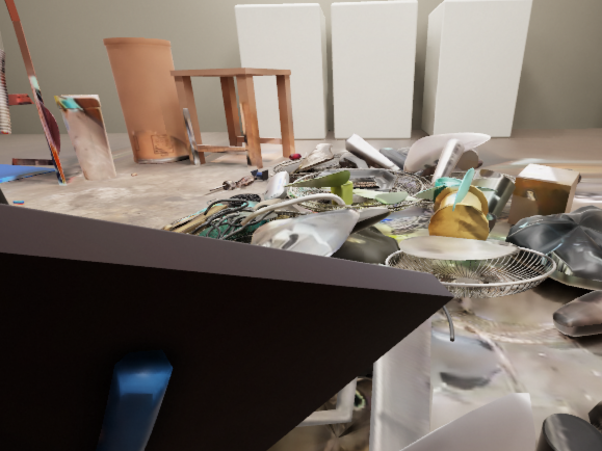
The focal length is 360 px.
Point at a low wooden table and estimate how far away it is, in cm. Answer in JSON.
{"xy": [244, 87], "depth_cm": 162.7}
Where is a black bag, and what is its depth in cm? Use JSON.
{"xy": [586, 241], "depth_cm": 68.4}
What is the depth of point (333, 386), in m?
0.12
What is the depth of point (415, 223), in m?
1.07
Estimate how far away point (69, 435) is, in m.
0.08
